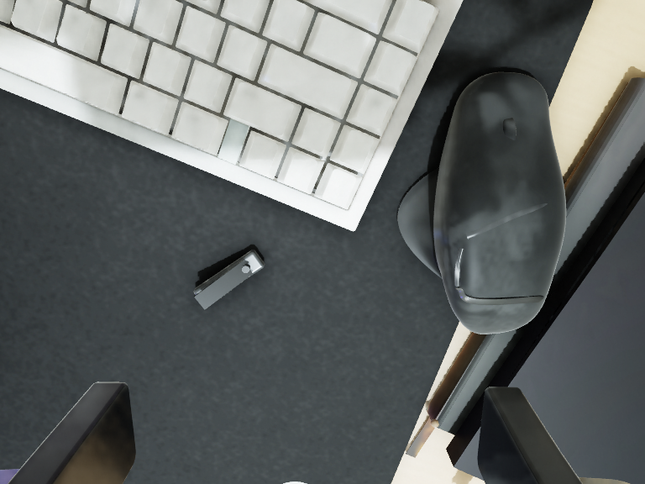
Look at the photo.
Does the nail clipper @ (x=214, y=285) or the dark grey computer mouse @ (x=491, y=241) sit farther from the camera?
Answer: the nail clipper
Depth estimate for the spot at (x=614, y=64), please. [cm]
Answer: roughly 25.2 cm
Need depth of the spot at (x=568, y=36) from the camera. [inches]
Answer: roughly 9.6 in
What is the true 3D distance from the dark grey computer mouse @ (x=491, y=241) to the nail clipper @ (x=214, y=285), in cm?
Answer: roughly 13.8 cm
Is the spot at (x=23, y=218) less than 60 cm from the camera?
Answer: yes
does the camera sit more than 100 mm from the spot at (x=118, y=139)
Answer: yes
